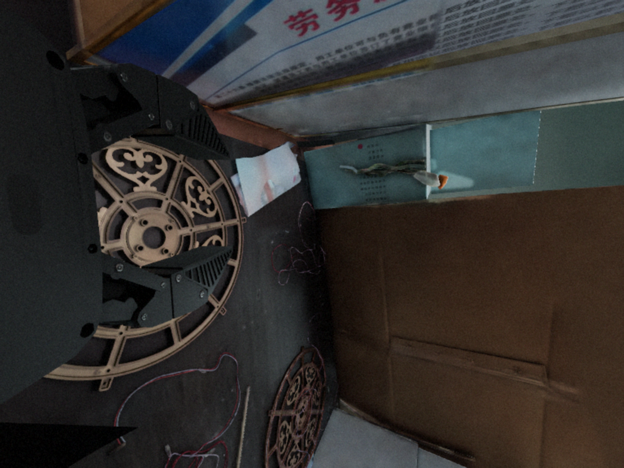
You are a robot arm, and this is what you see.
Which has the larger distance to the camera, the bronze lattice disc near column 135, row 223 or the reddish lattice disc near column 307, row 402? Reply in plain English. Answer: I'd go with the reddish lattice disc.
What's the 3D distance the reddish lattice disc near column 307, row 402 to the framed panel near column 569, row 60? Reply in plain English. Answer: approx 26.7 inches
What distance separates the framed panel near column 569, row 60 from the camera? Reply in plain English. Answer: It's 9.1 inches away.
Work out how far the point at column 568, row 269 is from the camera's viewpoint. Reply in plain English. Answer: Around 15.1 inches.
